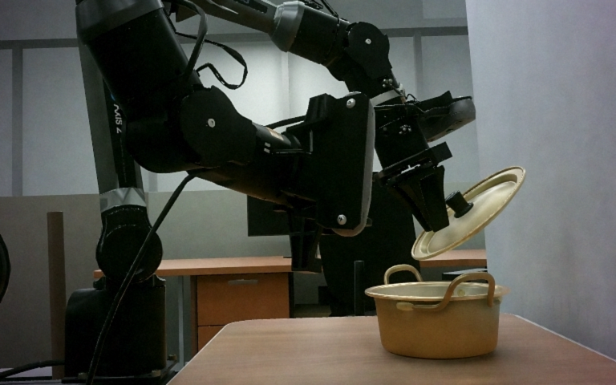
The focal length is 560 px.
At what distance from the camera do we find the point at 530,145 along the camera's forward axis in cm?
80.0

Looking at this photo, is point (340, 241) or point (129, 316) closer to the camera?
point (129, 316)

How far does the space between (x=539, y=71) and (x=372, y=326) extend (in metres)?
0.426

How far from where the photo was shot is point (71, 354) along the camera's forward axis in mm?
544

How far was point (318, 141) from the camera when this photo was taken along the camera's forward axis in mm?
449

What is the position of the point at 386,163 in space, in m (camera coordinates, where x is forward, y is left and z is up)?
(0.656, -0.092, 0.034)

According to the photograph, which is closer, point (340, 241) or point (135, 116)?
point (135, 116)

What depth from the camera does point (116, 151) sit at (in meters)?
0.568

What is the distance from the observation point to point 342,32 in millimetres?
642

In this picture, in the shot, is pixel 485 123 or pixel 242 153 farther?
pixel 485 123

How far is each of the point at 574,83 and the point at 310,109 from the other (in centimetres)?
33.7

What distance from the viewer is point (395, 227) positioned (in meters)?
2.193

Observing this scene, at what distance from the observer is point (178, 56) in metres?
0.371

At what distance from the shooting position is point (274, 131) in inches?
17.68

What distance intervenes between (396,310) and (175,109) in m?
0.360

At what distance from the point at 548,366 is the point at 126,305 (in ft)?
1.383

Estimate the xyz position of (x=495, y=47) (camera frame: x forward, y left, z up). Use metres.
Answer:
(0.942, -0.316, 0.244)
